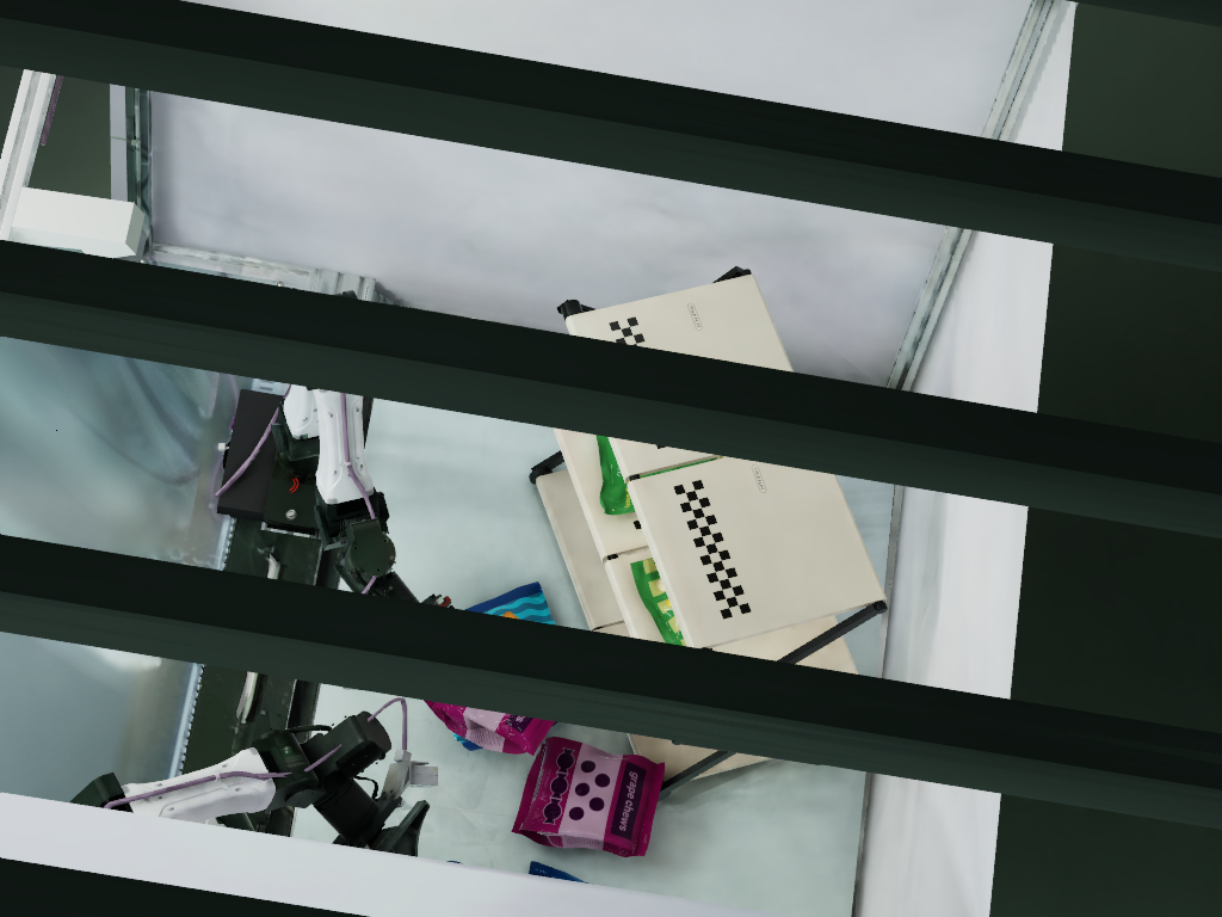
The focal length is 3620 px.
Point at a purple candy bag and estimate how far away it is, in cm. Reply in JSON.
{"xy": [591, 787], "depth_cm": 451.4}
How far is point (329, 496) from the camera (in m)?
4.46
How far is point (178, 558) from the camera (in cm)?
467.5
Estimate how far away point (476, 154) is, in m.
4.65
